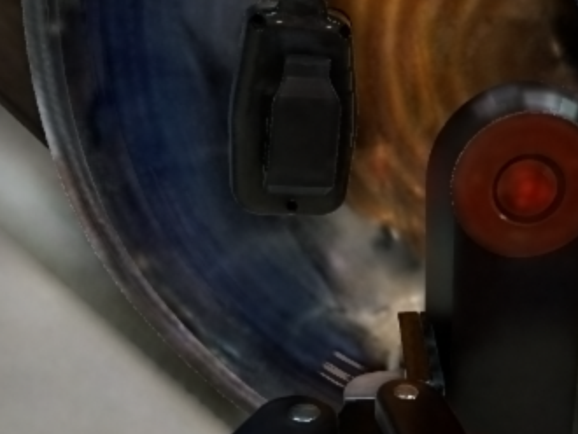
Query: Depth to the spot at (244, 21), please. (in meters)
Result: Roughly 0.198 meters from the viewpoint.
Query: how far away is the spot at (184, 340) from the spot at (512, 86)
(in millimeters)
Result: ~135 millimeters
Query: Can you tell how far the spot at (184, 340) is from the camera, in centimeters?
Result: I'd estimate 22.5 centimeters.
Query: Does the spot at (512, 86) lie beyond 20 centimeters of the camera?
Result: No
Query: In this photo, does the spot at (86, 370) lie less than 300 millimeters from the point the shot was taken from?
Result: Yes
